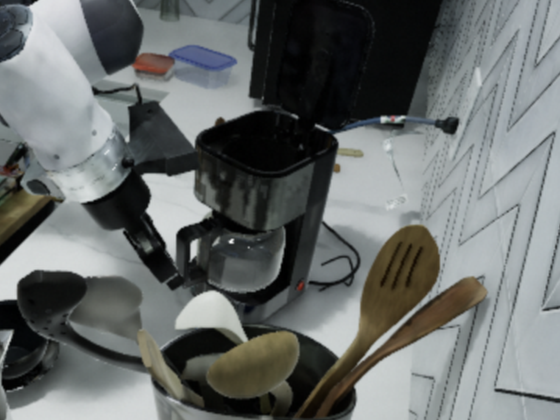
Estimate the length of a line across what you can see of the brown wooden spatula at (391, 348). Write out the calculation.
True span ≈ 19.3 cm
Edge pixels: (324, 400), (480, 282)
Span in the image = sqrt((480 - 324)^2 + (400 - 282)^2) = 196 px
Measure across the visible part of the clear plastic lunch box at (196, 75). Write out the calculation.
True span ≈ 14.3 cm
Edge pixels: (174, 73), (229, 79)
Span in the image = sqrt((229 - 174)^2 + (79 - 73)^2) = 55 px
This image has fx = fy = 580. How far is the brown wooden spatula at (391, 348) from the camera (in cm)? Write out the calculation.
Distance from the camera = focal length * true span / span in the image = 580 * 19.3 / 196 = 57.1 cm
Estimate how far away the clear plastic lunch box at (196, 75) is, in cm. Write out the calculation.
Distance from the camera = focal length * true span / span in the image = 580 * 14.3 / 55 = 150.8 cm
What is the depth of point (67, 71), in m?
0.53
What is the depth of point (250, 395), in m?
0.42
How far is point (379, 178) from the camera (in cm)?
122.0
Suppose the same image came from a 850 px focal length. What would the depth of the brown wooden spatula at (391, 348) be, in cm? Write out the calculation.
Distance from the camera = focal length * true span / span in the image = 850 * 19.3 / 196 = 83.7 cm
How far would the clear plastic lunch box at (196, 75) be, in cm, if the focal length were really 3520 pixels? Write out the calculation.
Distance from the camera = focal length * true span / span in the image = 3520 * 14.3 / 55 = 915.2 cm
